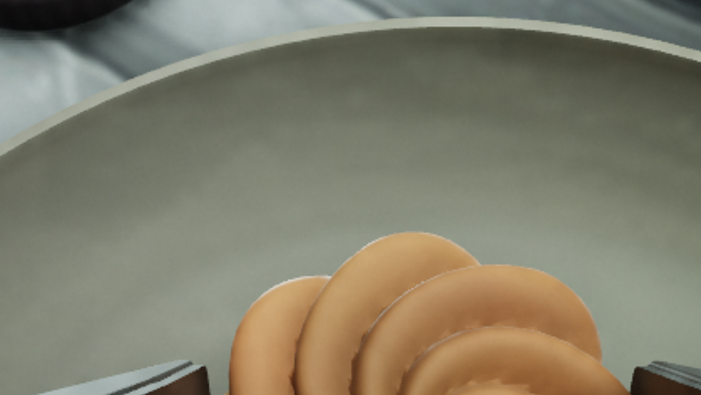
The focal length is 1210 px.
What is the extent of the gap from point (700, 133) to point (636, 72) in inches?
0.49

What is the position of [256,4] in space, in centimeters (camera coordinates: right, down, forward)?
(-1.4, -2.9, 18.3)

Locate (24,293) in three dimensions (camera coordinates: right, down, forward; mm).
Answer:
(-42, 12, 159)

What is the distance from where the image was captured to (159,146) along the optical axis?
6.25 inches

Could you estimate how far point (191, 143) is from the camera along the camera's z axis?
0.160 metres

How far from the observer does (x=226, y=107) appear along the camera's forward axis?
0.158m

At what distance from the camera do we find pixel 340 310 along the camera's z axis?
108 millimetres

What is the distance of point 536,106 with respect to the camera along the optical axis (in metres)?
0.161

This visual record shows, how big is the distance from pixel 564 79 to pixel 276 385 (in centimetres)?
6.9

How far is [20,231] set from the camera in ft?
0.514

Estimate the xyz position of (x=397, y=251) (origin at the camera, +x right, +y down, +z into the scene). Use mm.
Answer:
(4, 5, 111)

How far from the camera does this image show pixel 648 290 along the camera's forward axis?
0.163m

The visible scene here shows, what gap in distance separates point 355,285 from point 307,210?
0.189ft

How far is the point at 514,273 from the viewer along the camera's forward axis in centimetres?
10.9

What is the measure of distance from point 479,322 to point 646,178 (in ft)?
0.207

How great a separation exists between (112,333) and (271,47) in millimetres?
44

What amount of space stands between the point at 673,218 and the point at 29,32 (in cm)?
9.7

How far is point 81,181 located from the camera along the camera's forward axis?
0.157m
